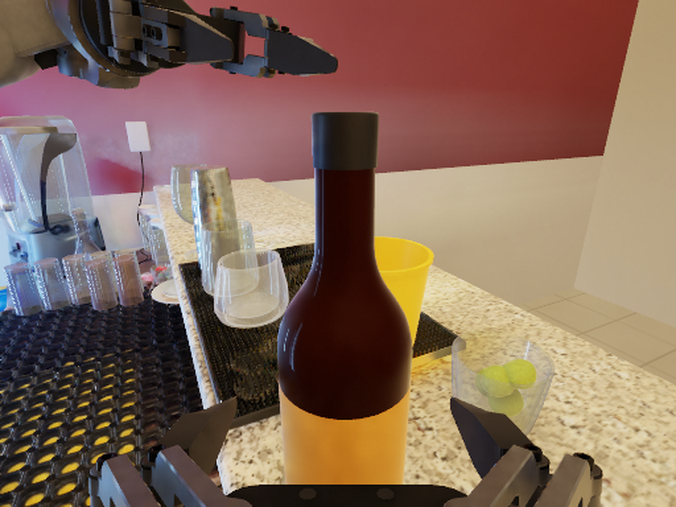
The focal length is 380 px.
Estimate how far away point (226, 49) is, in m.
0.158
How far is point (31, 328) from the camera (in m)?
1.001
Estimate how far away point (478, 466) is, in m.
0.142
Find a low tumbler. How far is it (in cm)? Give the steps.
Location: (235, 293)
Edge pixels: (213, 288), (287, 288)
Span in the image = 287 - 213 = 74 px
Physical span ≈ 9.6 cm
Depth = focal length · physical span / span in the image = 380 · 9.6 / 74 = 49.3 cm
